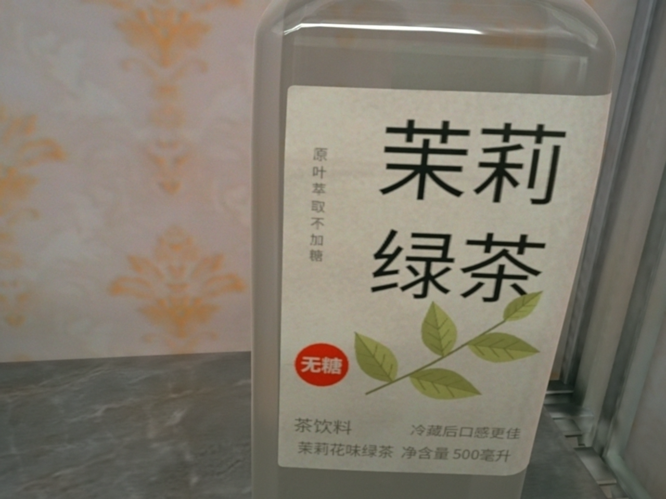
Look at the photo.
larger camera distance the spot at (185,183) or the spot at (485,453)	spot at (185,183)
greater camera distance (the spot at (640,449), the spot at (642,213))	spot at (640,449)
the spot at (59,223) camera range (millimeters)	277
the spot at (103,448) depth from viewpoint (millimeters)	249
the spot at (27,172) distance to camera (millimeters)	267
